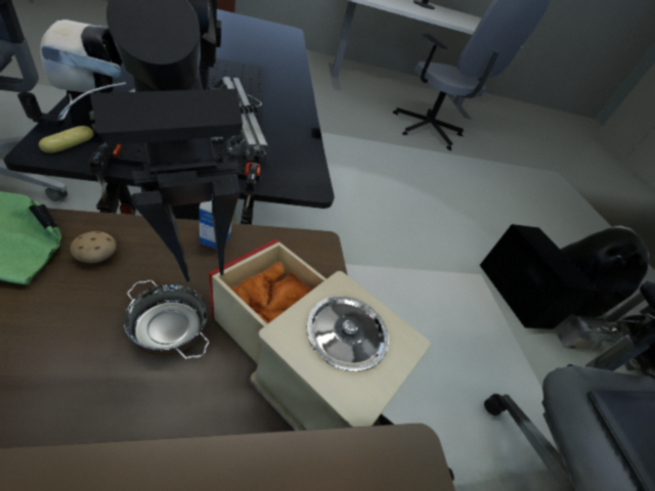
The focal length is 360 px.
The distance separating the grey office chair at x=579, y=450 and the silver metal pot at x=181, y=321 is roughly 884 millimeters.
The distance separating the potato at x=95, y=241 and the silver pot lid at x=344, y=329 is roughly 388 millimeters.
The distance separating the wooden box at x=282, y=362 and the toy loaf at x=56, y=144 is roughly 617 millimeters.
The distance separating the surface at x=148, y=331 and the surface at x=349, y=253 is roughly 1297 millimeters.
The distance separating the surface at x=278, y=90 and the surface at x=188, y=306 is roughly 804 millimeters.
